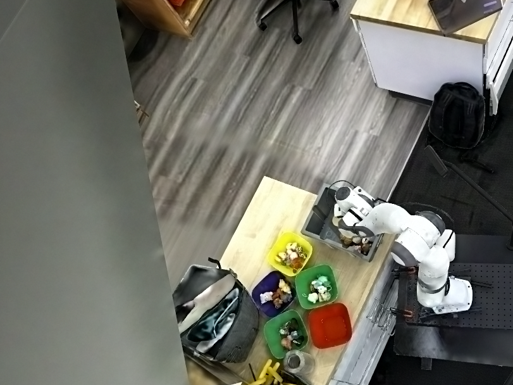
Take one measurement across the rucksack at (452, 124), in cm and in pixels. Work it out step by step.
True size ≈ 41.6 cm
Opposite edges: (428, 121), (492, 129)
Size in pixels = √((492 − 428)² + (129 − 121)²) = 64 px
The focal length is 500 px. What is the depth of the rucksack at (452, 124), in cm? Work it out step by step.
Distance = focal length × true size / size in pixels = 500 × 41.6 / 64 = 325.0 cm
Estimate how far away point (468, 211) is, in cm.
324.9
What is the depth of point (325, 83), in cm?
388.2
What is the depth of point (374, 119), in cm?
366.0
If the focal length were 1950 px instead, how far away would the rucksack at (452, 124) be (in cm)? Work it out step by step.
Distance = focal length × true size / size in pixels = 1950 × 41.6 / 64 = 1267.5 cm
